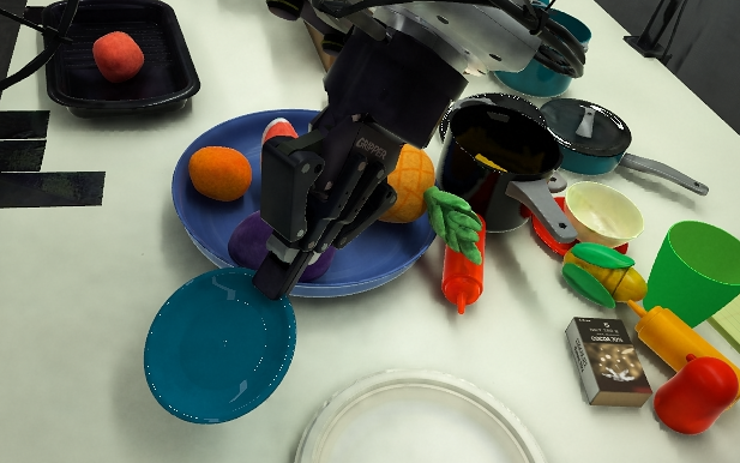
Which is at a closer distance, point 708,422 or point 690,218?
point 708,422

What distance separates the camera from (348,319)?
0.533 m

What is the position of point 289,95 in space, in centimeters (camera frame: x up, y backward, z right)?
(16.4, -76.6, -9.7)

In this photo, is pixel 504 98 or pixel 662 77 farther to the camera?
pixel 662 77

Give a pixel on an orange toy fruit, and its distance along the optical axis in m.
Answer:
[226, 176], 0.576 m

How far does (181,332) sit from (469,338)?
0.244 m

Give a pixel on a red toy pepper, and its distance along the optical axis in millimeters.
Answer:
[685,392], 485 millimeters

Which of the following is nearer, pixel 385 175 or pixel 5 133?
pixel 385 175

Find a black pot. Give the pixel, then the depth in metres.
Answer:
[473, 131], 0.675 metres

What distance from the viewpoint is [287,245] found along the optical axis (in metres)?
0.379

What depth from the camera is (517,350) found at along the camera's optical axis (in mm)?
538

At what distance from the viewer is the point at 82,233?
0.555 meters

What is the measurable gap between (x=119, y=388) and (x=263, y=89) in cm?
42.3

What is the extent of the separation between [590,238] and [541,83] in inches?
11.63

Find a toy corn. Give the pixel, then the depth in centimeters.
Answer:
(589, 263), 58.3 centimeters

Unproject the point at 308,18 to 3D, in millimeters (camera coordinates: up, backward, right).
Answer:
(139, -416, -40)

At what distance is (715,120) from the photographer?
0.892 m

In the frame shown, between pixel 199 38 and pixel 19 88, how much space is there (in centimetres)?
23.1

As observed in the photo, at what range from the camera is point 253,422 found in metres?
0.452

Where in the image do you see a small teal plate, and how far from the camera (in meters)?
(216,332), 0.403 meters

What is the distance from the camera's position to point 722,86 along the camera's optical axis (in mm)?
1195

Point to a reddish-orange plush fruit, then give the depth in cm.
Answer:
(125,59), 70.3 cm

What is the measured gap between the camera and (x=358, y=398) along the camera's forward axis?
1.519 ft
